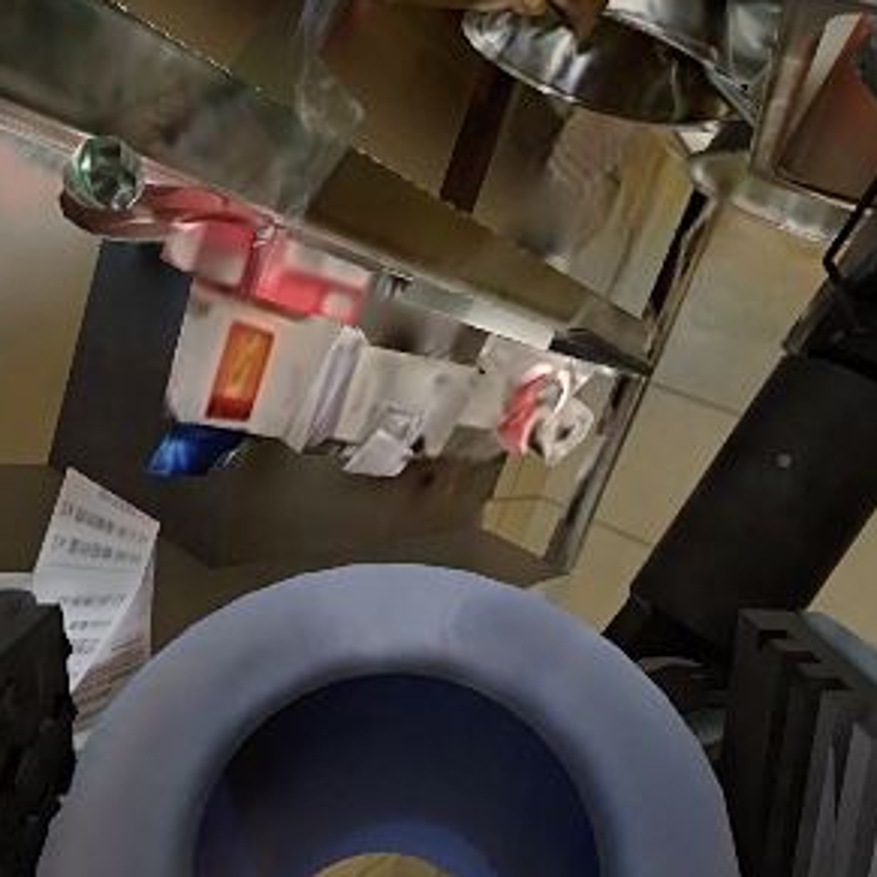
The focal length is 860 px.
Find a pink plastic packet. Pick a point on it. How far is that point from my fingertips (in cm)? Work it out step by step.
Where the fingertips would meet: at (407, 739), depth ~ 7.0 cm
Pink plastic packet: at (200, 254), depth ~ 39.6 cm
Ahead = object depth - fingertip depth = 39.6 - 7.0 = 32.6 cm
Right of the fingertips ~ -9.3 cm
Down from the fingertips ~ -13.9 cm
Straight-line distance = sqrt(ahead**2 + right**2 + down**2) = sqrt(32.6**2 + (-9.3)**2 + (-13.9)**2) = 36.6 cm
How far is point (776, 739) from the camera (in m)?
0.061
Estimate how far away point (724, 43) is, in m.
0.659
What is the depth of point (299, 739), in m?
0.080
